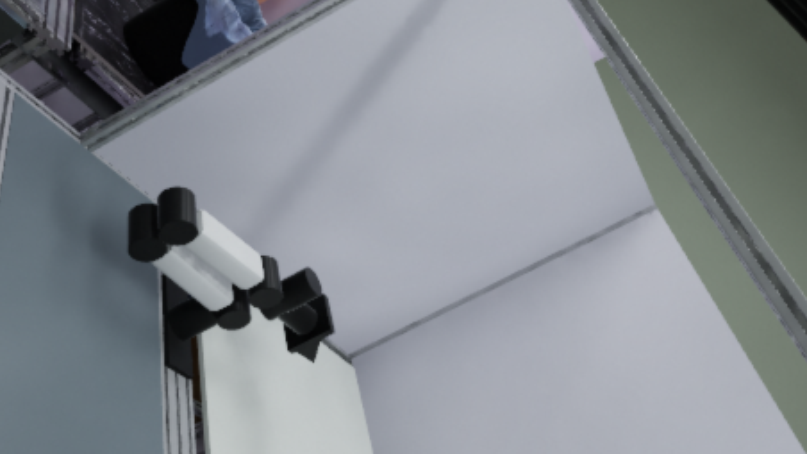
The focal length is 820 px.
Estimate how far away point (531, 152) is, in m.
1.886
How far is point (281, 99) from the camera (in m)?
1.606
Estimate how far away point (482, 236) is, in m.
2.063
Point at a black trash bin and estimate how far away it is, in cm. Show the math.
Pixel: (163, 34)
Endpoints: (134, 60), (194, 22)
Size in pixels = √((194 − 134)² + (60 − 22)²) = 71 px
Real size ≈ 17.5 cm
Depth = focal length × real size ÷ size in pixels = 820 × 17.5 ÷ 71 = 202.1 cm
